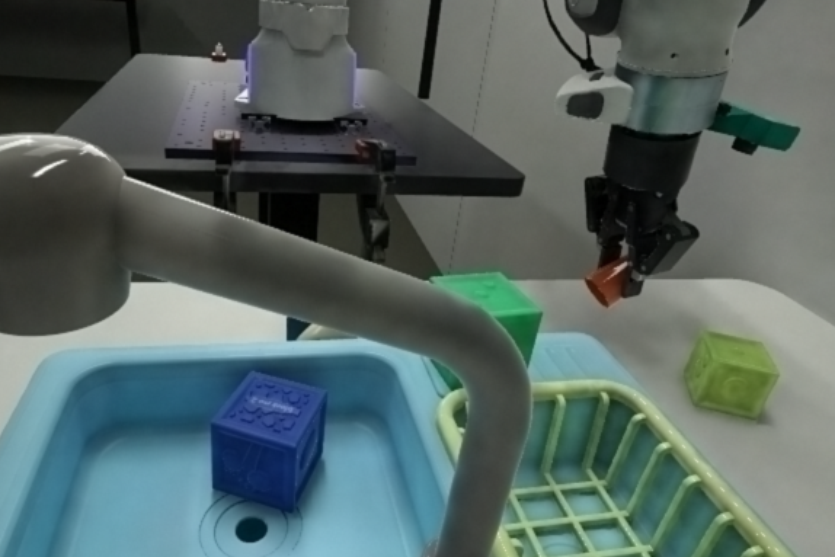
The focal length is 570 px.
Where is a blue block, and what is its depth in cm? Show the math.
Location: (262, 455)
Edges: (248, 500), (284, 379)
Apparent size = sqrt((284 - 248)^2 + (500 - 379)^2) = 126 px
Physical size ≈ 7.4 cm
Distance = focal length * physical size / apparent size = 570 * 7.4 / 126 = 33.5 cm
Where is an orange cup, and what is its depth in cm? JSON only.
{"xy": [607, 288], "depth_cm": 58.8}
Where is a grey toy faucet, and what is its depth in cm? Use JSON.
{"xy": [34, 263], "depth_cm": 9.6}
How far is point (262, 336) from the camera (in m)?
0.567
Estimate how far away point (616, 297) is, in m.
0.592
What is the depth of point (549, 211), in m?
1.393
